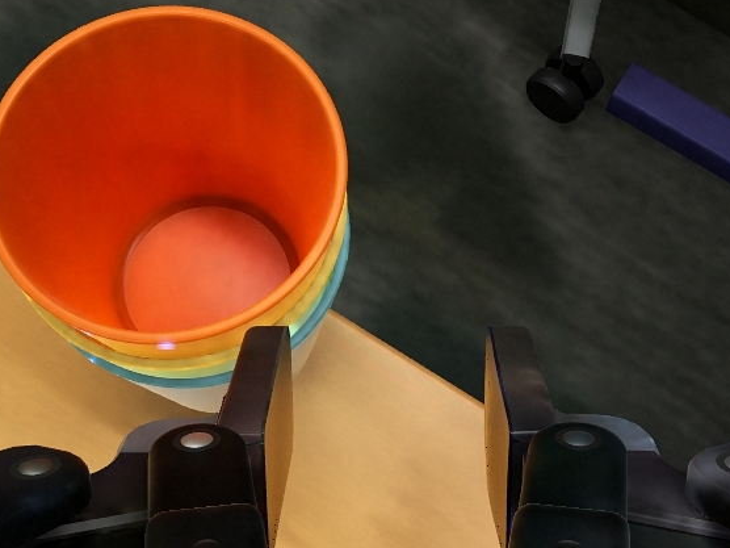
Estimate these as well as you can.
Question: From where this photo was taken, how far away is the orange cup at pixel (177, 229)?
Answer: 330 millimeters or so.

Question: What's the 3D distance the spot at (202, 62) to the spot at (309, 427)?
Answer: Roughly 126 millimeters.

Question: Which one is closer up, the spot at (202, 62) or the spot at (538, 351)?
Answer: The spot at (202, 62) is nearer the lens.

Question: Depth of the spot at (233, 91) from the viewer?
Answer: It's roughly 283 millimeters from the lens.

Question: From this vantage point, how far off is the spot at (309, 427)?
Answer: That's 354 millimeters.

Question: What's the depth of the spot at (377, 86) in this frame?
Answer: The spot at (377, 86) sits about 1218 millimeters away.

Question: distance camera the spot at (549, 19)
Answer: I'd estimate 1246 millimeters.

